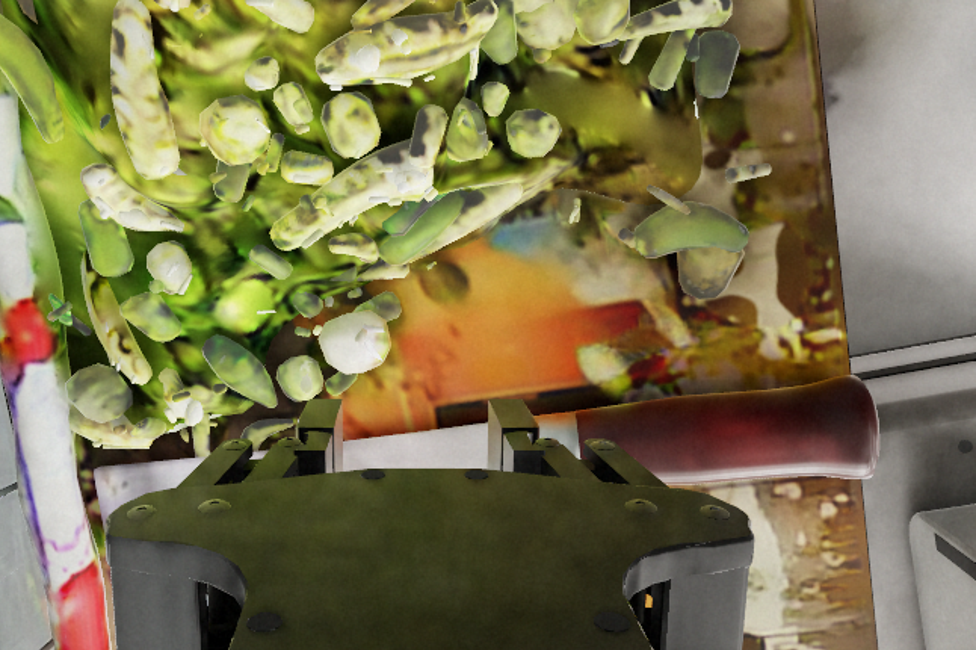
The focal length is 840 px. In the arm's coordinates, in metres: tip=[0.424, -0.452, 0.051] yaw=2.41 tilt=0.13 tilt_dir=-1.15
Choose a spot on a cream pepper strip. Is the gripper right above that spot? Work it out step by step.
Cream pepper strip: pixel (109, 315)
Spot straight below the gripper: (453, 338)
Error right in the picture ≈ -0.133 m
Error up in the picture ≈ 0.010 m
Picture right, in the arm's axes = (cos(yaw), sin(yaw)) = (cos(2.41), sin(2.41)) = (-0.744, 0.668)
Picture up, in the arm's axes = (-sin(yaw), cos(yaw)) = (-0.668, -0.744)
Move = error right * picture right + error up * picture up = -0.133 * (-0.744, 0.668) + 0.010 * (-0.668, -0.744) = (0.092, -0.096) m
Goal = tip + move = (0.424, -0.452) + (0.092, -0.096) = (0.516, -0.548) m
Distance to move = sqrt(0.092^2 + (-0.096)^2) = 0.133 m
Lined up (within 0.02 m)? 0.133 >= 0.02, so no
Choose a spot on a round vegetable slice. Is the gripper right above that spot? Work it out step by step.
Round vegetable slice: pixel (355, 334)
Spot straight below the gripper: (453, 338)
Error right in the picture ≈ -0.037 m
Error up in the picture ≈ 0.003 m
Picture right, in the arm's axes = (cos(yaw), sin(yaw)) = (cos(2.41), sin(2.41)) = (-0.744, 0.668)
Picture up, in the arm's axes = (-sin(yaw), cos(yaw)) = (-0.668, -0.744)
Move = error right * picture right + error up * picture up = -0.037 * (-0.744, 0.668) + 0.003 * (-0.668, -0.744) = (0.026, -0.027) m
Goal = tip + move = (0.424, -0.452) + (0.026, -0.027) = (0.450, -0.479) m
Distance to move = sqrt(0.026^2 + (-0.027)^2) = 0.037 m
Lined up (within 0.02 m)? 0.037 >= 0.02, so no
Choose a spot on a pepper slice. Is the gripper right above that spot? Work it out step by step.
Pepper slice: pixel (715, 262)
Spot straight below the gripper: (453, 338)
Error right in the picture ≈ 0.095 m
Error up in the picture ≈ 0.032 m
Picture right, in the arm's axes = (cos(yaw), sin(yaw)) = (cos(2.41), sin(2.41)) = (-0.744, 0.668)
Picture up, in the arm's axes = (-sin(yaw), cos(yaw)) = (-0.668, -0.744)
Move = error right * picture right + error up * picture up = 0.095 * (-0.744, 0.668) + 0.032 * (-0.668, -0.744) = (-0.092, 0.040) m
Goal = tip + move = (0.424, -0.452) + (-0.092, 0.040) = (0.332, -0.412) m
Distance to move = sqrt((-0.092)^2 + 0.040^2) = 0.100 m
Lined up (within 0.02 m)? 0.100 >= 0.02, so no
